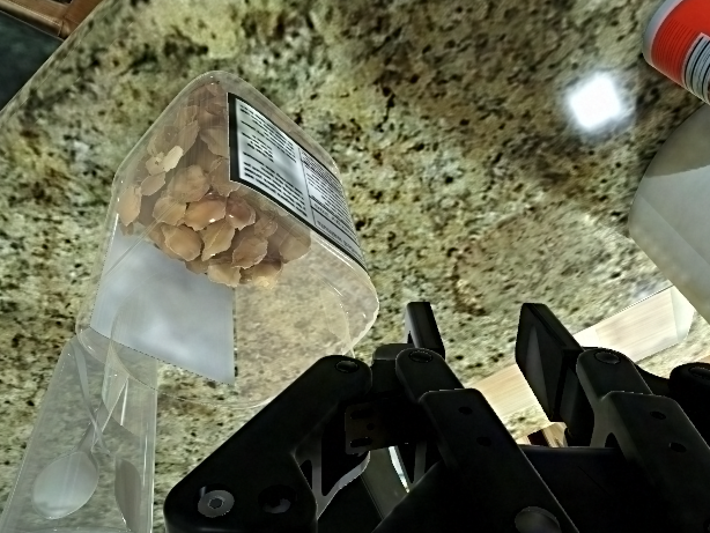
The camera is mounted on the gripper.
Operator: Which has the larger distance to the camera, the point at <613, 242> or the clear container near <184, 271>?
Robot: I'd go with the point at <613, 242>.
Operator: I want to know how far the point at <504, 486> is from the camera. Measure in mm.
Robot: It's about 74 mm away.
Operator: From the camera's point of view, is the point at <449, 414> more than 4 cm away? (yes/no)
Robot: Yes.
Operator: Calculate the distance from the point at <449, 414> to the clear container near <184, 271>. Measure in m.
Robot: Around 0.13 m.
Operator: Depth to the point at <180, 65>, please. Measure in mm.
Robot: About 278 mm from the camera.
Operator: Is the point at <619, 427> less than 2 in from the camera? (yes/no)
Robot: No.
